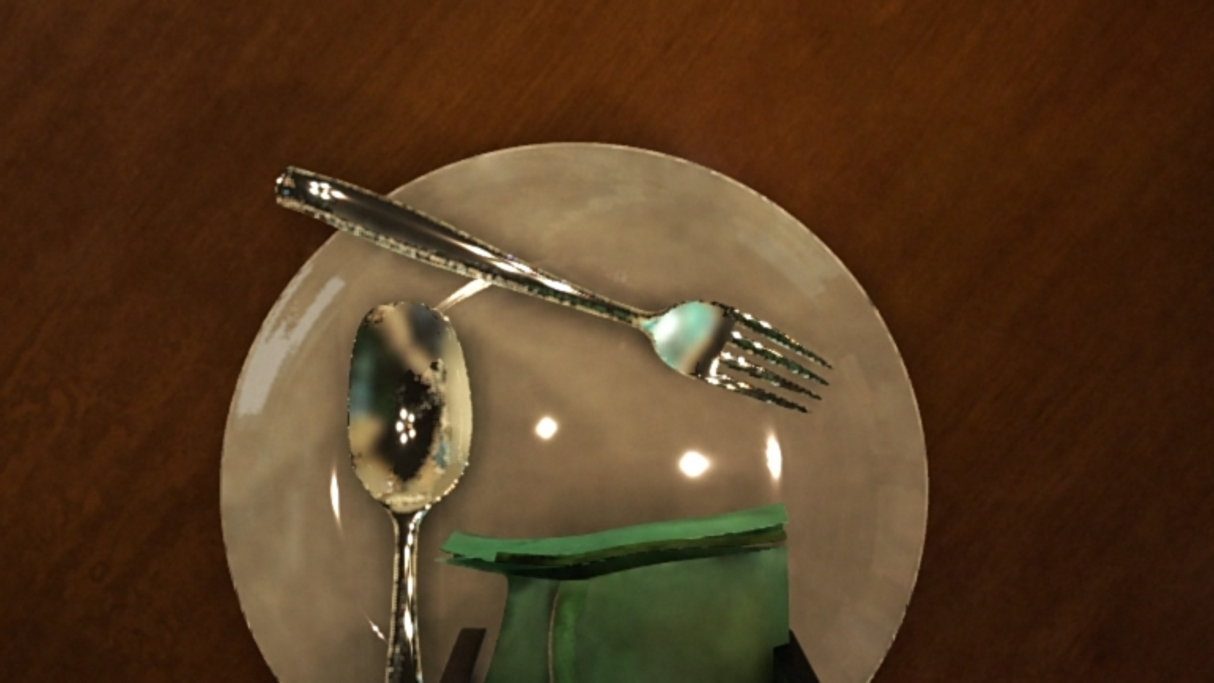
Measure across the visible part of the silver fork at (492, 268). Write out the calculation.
Actual span ≈ 18.0 cm
Edges: (275, 196), (824, 380)
Span in pixels = √((824 − 275)² + (380 − 196)²) = 579 px
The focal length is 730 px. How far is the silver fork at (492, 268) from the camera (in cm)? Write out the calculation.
Depth = focal length × actual span ÷ span in pixels = 730 × 18.0 ÷ 579 = 22.7 cm
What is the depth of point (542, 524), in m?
0.251
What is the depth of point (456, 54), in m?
0.247
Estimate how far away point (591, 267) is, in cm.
24.5
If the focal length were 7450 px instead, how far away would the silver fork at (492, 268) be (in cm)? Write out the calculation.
Depth = focal length × actual span ÷ span in pixels = 7450 × 18.0 ÷ 579 = 231.6 cm
